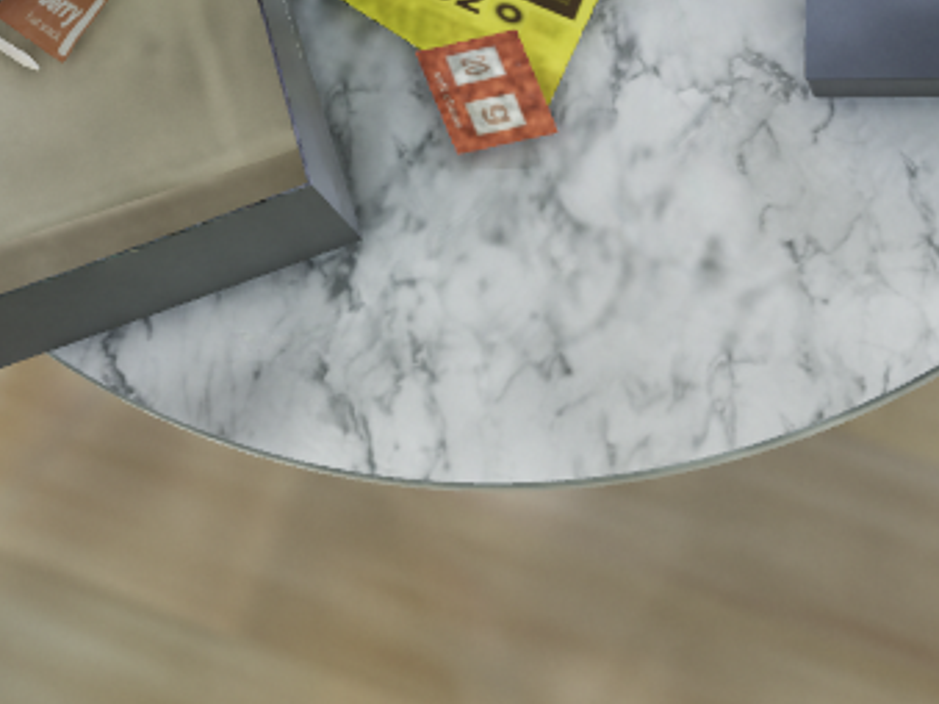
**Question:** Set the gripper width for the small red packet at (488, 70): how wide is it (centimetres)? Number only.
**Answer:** 6

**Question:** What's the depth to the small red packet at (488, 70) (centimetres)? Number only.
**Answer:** 143

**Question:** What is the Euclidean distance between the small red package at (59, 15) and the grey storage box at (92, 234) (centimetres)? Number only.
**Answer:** 15

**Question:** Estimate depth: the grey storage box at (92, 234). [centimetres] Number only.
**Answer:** 145

